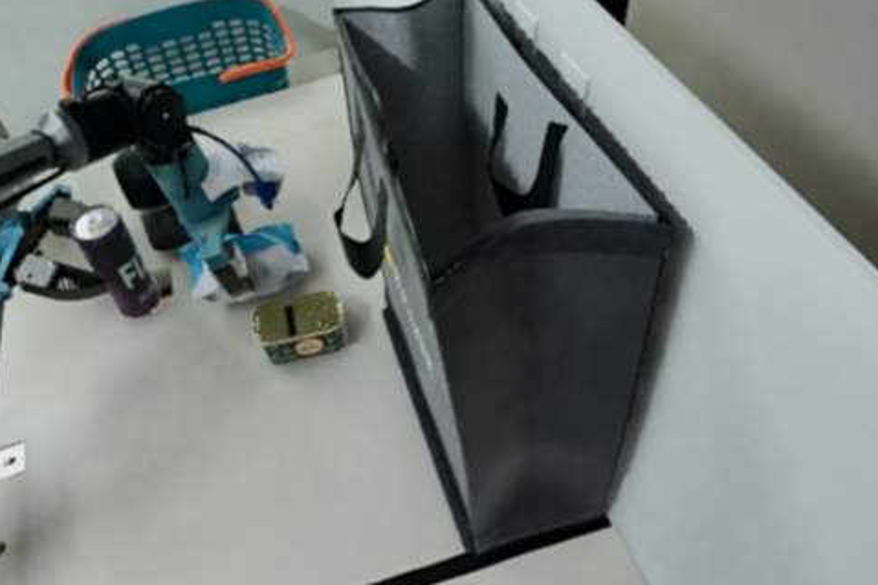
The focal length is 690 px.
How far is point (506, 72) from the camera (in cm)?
49.0
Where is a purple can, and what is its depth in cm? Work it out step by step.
Position in the image: (116, 255)
Edge pixels: (95, 272), (139, 249)
Apparent size = √((139 - 95)² + (272 - 249)²) = 50 px
Real size ≈ 5.5 cm
Distance = focal length × real size / apparent size = 690 × 5.5 / 50 = 75.9 cm
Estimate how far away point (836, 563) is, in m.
0.329
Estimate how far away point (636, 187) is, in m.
0.369
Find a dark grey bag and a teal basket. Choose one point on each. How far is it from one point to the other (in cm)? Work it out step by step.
Dark grey bag: at (561, 301), depth ≈ 40.5 cm
Teal basket: at (88, 48), depth ≈ 125.4 cm
Offset in the image plane ≈ 70.1 cm
Depth offset = 125.4 - 40.5 = 84.9 cm
Total distance = √(offset in the image plane² + depth offset²) = √(70.1² + 84.9²) = 110.1 cm
